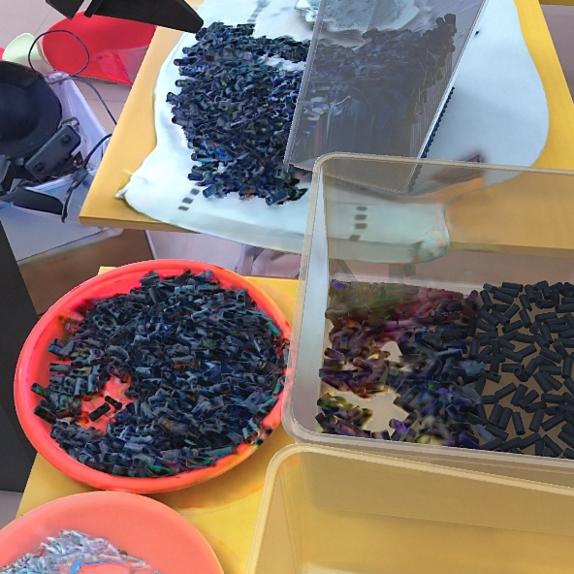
line length the red round tray at (38, 344) to the round coral-pink plate at (130, 515):
7.3 in
camera depth of the round coral-pink plate at (130, 515):
20.8 in
range delta the surface at (476, 157) minus the red round tray at (38, 344):
9.1 in
depth of the surface at (436, 339):
25.7 in
the surface at (476, 157) to the surface at (141, 52) dist:
47.2 in
closest between the surface at (134, 550) and the surface at (141, 52):
The surface at (134, 550)
